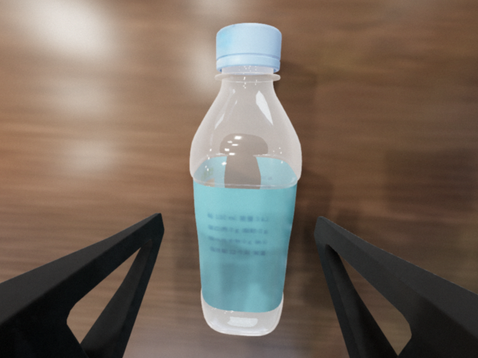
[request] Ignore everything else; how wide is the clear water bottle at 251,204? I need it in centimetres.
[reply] 4.9
